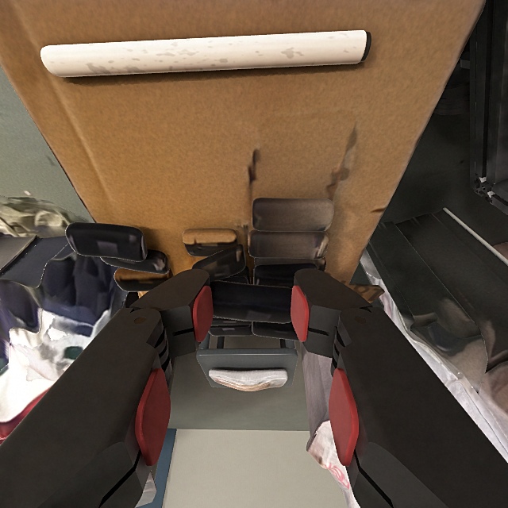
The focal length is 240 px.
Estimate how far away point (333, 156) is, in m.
0.22
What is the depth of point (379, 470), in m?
0.08
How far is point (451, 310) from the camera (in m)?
0.47
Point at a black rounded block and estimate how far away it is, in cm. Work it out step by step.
Pixel: (223, 298)
Opposite edges: (212, 298), (291, 306)
Size in pixels = sqrt((291 - 212)**2 + (306 - 298)**2) = 79 px
Real size ~ 6.0 cm
Depth = focal length * real size / size in pixels = 240 * 6.0 / 79 = 18.2 cm
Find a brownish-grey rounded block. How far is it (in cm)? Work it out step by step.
Pixel: (309, 248)
Opposite edges: (248, 243), (327, 245)
Size in pixels = sqrt((327 - 248)**2 + (245 - 243)**2) = 79 px
Real size ~ 9.0 cm
Depth = focal length * real size / size in pixels = 240 * 9.0 / 79 = 27.3 cm
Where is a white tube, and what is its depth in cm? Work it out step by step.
Pixel: (191, 56)
Opposite edges: (42, 61), (370, 46)
Size in pixels = sqrt((370 - 42)**2 + (61 - 46)**2) = 328 px
Real size ~ 22.3 cm
Depth = focal length * real size / size in pixels = 240 * 22.3 / 328 = 16.3 cm
